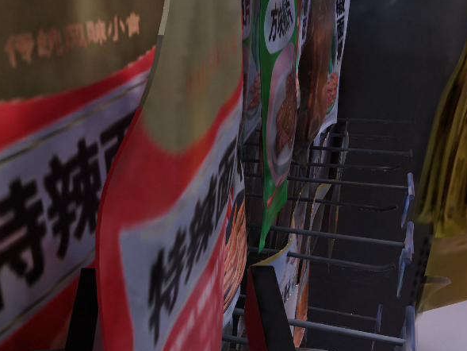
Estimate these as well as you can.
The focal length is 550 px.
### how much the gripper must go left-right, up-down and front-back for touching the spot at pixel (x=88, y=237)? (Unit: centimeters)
left by 2.6 cm; up by 1.2 cm; forward by 1.1 cm

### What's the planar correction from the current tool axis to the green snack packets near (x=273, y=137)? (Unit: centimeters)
right by 8.8 cm; down by 8.6 cm

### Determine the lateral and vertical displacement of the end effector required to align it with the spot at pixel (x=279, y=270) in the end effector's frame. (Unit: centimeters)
right by 11.9 cm; down by 25.5 cm

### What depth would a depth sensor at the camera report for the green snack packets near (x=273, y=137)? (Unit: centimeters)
45.3 cm

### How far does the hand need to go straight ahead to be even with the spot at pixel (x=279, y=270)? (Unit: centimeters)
32.8 cm

